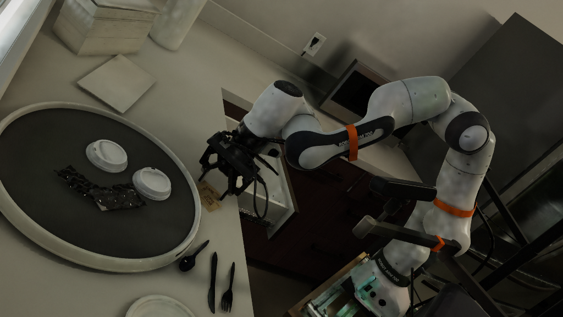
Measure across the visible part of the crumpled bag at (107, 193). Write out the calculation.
True size ≈ 16.4 cm
Edge pixels: (64, 181), (145, 205)
Size in the image = √((145 − 64)² + (205 − 181)²) = 84 px
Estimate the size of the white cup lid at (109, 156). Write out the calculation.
True size ≈ 9.1 cm
Edge pixels: (87, 145), (126, 165)
Size in the image = √((126 − 87)² + (165 − 145)²) = 44 px
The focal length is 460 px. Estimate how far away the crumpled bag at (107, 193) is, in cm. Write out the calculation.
Depth = focal length × true size ÷ size in the image = 460 × 16.4 ÷ 84 = 89.8 cm
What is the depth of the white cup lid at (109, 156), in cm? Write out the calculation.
Depth = focal length × true size ÷ size in the image = 460 × 9.1 ÷ 44 = 95.1 cm
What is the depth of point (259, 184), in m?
1.69
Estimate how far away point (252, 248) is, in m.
2.33
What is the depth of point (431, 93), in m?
1.07
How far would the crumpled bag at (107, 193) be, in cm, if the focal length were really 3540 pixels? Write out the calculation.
Depth = focal length × true size ÷ size in the image = 3540 × 16.4 ÷ 84 = 691.1 cm
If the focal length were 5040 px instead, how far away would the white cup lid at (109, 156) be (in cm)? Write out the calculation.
Depth = focal length × true size ÷ size in the image = 5040 × 9.1 ÷ 44 = 1042.4 cm
